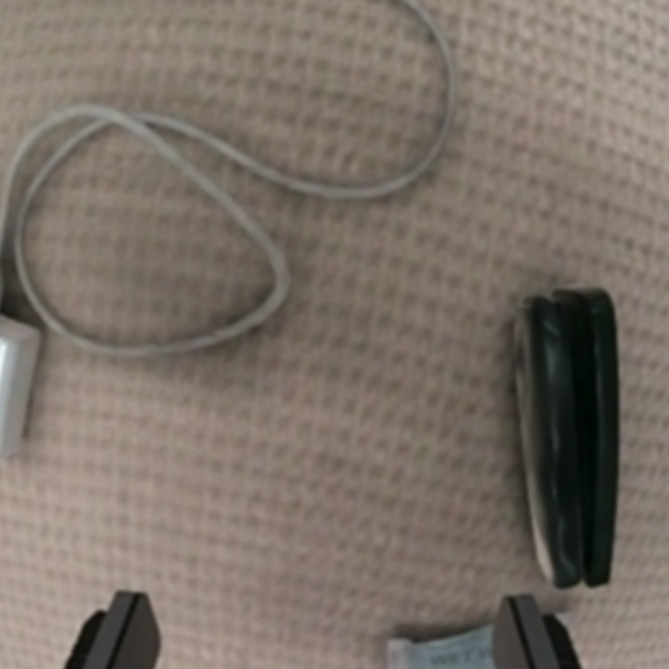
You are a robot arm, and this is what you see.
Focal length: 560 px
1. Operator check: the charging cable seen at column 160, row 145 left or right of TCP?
Left
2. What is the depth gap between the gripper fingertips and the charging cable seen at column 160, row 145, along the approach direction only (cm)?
6.2 centimetres
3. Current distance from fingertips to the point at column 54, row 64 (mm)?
217 millimetres
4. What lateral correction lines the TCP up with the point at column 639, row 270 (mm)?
Right: 125 millimetres
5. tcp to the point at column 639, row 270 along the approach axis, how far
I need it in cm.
10.7 centimetres
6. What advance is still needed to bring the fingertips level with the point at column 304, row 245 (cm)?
10.3 centimetres
